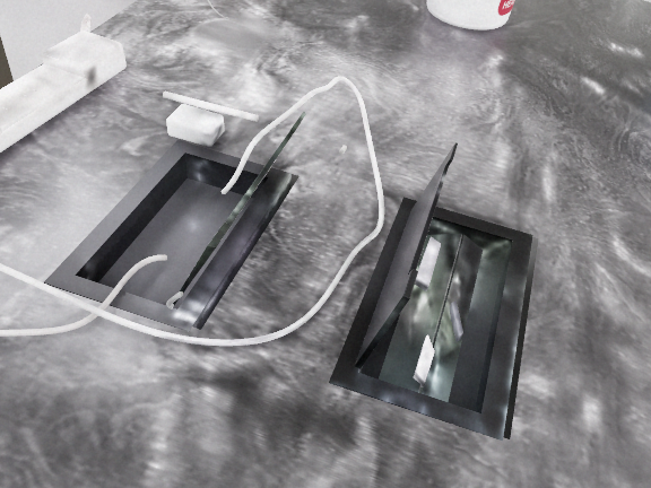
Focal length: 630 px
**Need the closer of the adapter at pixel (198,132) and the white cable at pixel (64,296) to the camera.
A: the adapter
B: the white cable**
B

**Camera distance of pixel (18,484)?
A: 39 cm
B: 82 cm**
A

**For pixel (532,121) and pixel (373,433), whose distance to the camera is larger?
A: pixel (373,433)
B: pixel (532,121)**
B

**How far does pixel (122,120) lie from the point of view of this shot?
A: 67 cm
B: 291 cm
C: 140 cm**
A

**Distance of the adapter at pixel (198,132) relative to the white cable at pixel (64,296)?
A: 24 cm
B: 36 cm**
A

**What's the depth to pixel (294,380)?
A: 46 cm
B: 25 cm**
A

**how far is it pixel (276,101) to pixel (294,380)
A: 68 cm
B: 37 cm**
B

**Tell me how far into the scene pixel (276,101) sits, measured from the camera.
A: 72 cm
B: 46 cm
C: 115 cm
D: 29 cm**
A

